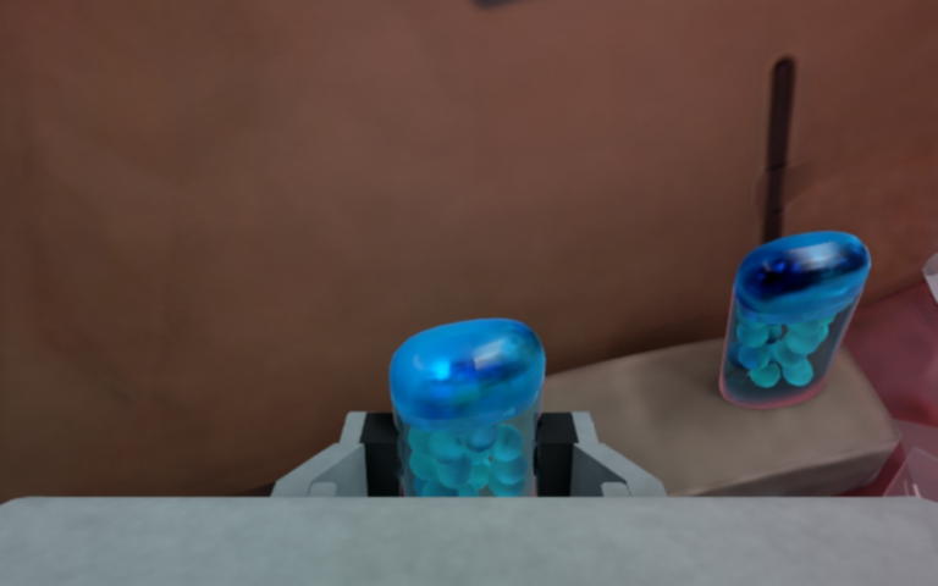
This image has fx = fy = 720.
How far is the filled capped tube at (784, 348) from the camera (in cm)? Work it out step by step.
True size ≈ 3.4 cm
Edge pixels: (724, 346), (837, 351)
Apparent size = √((837 − 724)² + (351 − 346)²) = 113 px
Depth = focal length × true size / apparent size = 720 × 3.4 / 113 = 21.7 cm
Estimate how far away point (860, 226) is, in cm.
26.8
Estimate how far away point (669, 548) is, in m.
0.129
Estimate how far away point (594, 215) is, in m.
0.238
